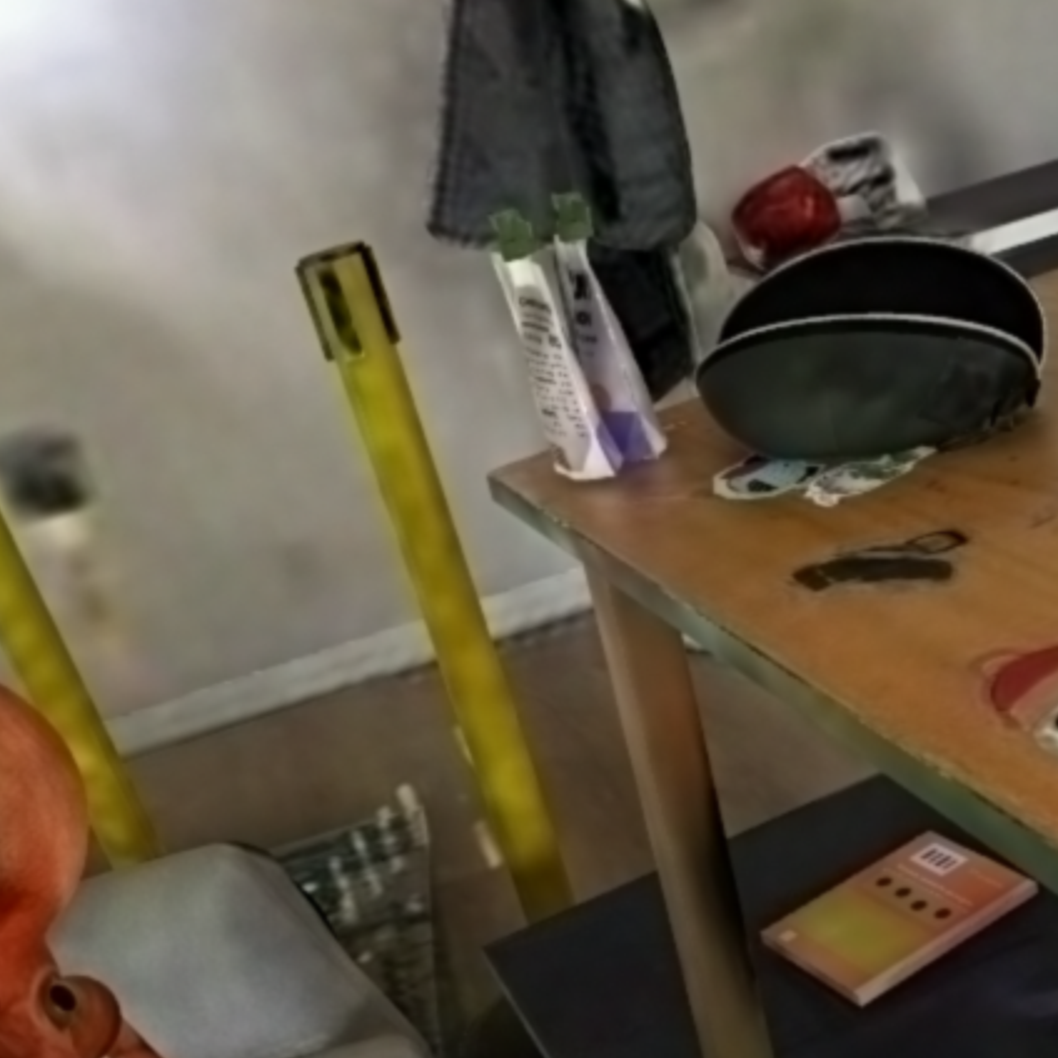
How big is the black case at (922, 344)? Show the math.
Actual size ≈ 15.8 cm
Opposite edges: (701, 357), (1045, 337)
Size in pixels = √((1045 − 701)² + (357 − 337)²) = 345 px
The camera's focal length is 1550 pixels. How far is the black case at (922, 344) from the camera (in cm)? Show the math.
Distance from the camera = focal length × actual size ÷ size in pixels = 1550 × 15.8 ÷ 345 = 71.0 cm
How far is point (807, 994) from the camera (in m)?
1.233
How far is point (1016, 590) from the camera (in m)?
0.538
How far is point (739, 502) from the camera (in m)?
0.686
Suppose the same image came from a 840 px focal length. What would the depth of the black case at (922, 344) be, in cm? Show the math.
Distance from the camera = focal length × actual size ÷ size in pixels = 840 × 15.8 ÷ 345 = 38.5 cm
